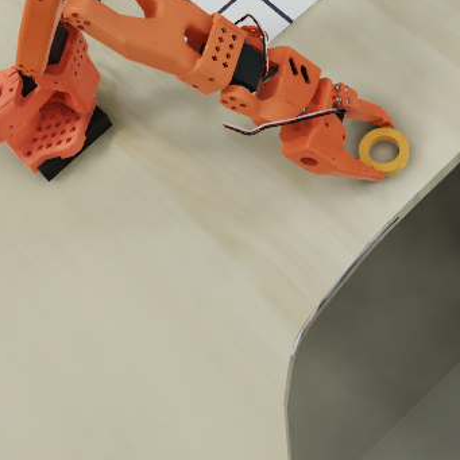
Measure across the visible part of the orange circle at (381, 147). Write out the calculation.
Real size ~ 4.3 cm
Endpoints: (365, 136), (406, 163)
Size in the image = sqrt((406 - 365)**2 + (163 - 136)**2) = 49 px
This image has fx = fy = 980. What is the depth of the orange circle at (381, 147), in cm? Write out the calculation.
Distance = focal length * real size / size in the image = 980 * 4.3 / 49 = 86.0 cm
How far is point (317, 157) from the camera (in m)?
0.773
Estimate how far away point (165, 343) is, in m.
0.809
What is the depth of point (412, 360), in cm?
151.7
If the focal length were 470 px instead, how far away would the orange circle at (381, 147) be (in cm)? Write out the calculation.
Distance = focal length * real size / size in the image = 470 * 4.3 / 49 = 41.2 cm
